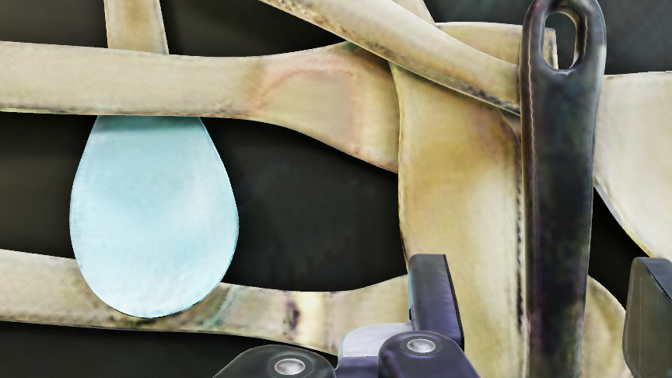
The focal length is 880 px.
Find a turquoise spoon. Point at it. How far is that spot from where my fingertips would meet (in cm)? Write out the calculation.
Where the fingertips would meet: at (535, 302), depth ≈ 17.0 cm
Turquoise spoon: at (125, 213), depth ≈ 31.4 cm
Ahead = object depth - fingertip depth = 31.4 - 17.0 = 14.4 cm
Right of the fingertips ≈ -12.1 cm
Down from the fingertips ≈ -1.9 cm
Distance = √(ahead² + right² + down²) = √(14.4² + (-12.1)² + (-1.9)²) = 18.9 cm
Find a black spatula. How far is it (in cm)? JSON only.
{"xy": [553, 134], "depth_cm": 30.6}
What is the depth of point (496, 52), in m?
0.338
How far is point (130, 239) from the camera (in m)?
0.311
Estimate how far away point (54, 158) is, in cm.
32.8
